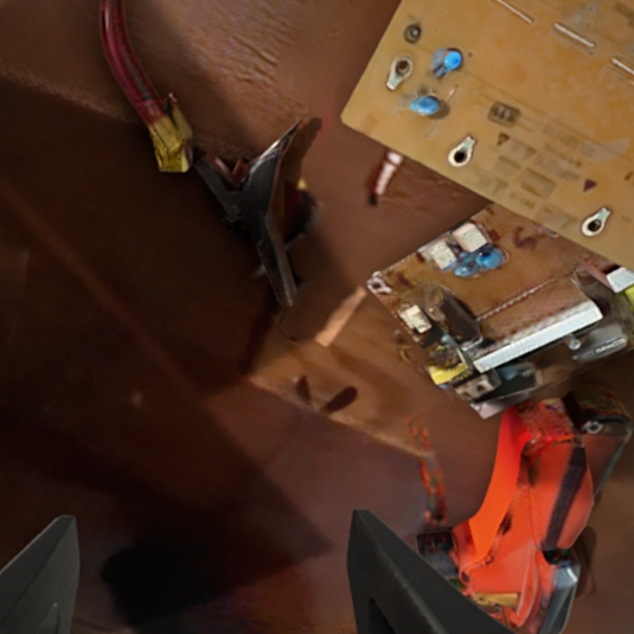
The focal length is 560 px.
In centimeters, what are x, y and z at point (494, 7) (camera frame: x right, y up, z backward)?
(6.0, 11.0, -20.7)

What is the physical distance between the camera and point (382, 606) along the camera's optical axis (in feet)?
0.307

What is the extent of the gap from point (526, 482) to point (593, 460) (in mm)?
34

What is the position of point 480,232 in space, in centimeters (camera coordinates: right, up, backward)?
(7.1, 4.0, -27.4)

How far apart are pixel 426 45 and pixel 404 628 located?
191mm

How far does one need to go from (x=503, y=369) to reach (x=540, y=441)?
0.130ft

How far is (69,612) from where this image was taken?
0.099 m

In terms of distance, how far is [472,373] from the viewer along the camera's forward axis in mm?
297

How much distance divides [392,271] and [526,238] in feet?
0.197

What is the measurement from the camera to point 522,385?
308mm

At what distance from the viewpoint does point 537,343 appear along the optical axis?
281 mm

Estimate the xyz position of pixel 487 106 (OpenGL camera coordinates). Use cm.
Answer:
(6.1, 8.0, -22.1)

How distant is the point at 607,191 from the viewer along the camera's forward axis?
0.241m

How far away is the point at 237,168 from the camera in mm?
258

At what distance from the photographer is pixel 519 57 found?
215 millimetres

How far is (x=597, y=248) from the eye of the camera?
0.822 ft
